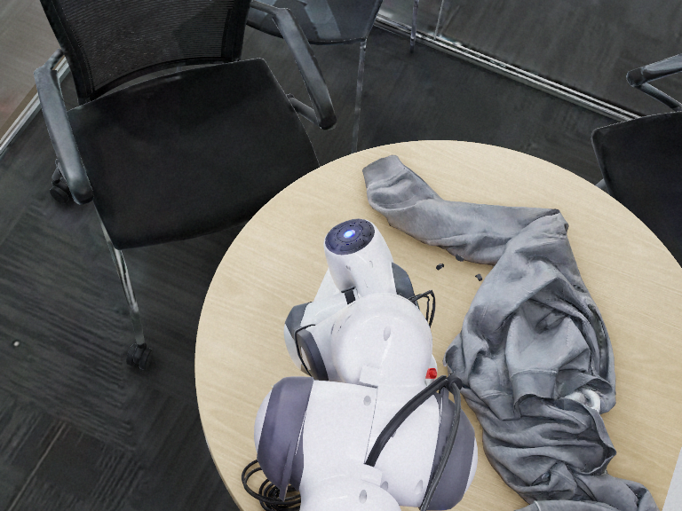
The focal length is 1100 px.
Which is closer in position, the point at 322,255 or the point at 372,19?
the point at 322,255

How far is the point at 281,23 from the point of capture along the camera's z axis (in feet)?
7.788

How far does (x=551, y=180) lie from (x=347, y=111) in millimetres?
1098

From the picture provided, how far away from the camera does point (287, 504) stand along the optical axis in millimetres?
1707

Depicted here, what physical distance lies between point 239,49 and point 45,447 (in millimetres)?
1021

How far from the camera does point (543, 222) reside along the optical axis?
1.981 m

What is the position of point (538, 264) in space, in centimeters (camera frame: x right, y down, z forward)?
(34.7, 1.6, 192.5)

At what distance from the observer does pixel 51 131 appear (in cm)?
220.1

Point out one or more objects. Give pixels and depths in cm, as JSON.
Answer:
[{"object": "grey sweatshirt", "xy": [543, 319], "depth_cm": 192.6}, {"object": "chair", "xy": [157, 173], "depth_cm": 232.4}]

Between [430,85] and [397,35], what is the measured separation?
0.206 metres

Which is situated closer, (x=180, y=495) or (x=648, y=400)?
(x=648, y=400)

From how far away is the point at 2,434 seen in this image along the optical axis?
8.325 ft

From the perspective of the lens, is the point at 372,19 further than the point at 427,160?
Yes

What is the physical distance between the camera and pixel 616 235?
204.4 cm

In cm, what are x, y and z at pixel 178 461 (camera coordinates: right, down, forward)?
(-37.7, 47.8, 253.9)

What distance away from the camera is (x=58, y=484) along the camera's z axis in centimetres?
248.9

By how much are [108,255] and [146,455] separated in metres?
0.547

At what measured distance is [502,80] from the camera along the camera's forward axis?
319.4 centimetres
